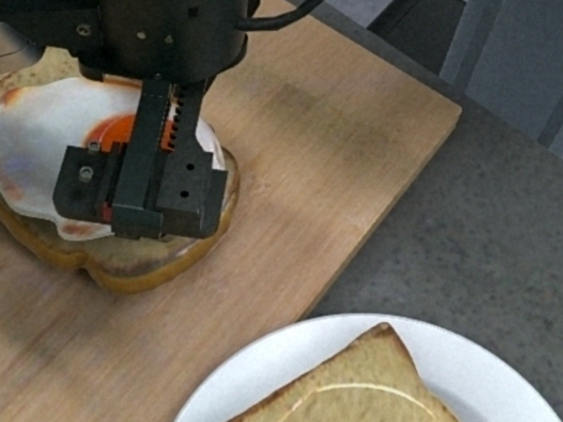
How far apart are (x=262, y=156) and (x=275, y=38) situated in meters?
0.083

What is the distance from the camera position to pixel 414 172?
50.7 cm

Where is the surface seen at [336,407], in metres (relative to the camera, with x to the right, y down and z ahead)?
(0.024, 0.086, 0.406)

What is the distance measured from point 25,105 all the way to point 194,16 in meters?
0.156

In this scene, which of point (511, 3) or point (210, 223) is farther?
point (511, 3)

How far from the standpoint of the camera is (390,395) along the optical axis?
1.353ft

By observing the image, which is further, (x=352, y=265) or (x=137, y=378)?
(x=352, y=265)

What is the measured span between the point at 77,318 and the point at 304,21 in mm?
225

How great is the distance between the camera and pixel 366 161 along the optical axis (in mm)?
506

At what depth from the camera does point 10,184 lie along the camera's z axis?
42.8 cm

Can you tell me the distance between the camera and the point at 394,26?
133.3 cm

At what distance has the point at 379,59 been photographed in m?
0.546

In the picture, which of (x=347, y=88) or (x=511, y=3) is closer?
(x=347, y=88)

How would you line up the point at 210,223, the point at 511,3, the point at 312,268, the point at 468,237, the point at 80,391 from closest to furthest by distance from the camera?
the point at 210,223, the point at 80,391, the point at 312,268, the point at 468,237, the point at 511,3

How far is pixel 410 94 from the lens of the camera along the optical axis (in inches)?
21.04

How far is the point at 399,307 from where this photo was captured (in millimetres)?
479

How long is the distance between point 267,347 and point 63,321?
9.4 centimetres

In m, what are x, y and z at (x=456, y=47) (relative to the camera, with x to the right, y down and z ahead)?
(0.186, -0.174, 1.001)

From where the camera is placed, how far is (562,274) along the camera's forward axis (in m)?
0.501

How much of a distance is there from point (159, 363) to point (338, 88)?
0.192 metres

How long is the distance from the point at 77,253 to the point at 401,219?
0.174m

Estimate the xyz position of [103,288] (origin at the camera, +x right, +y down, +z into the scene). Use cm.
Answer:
(-8.3, 3.6, 44.6)

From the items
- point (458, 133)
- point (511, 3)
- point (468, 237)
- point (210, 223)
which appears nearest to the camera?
point (210, 223)
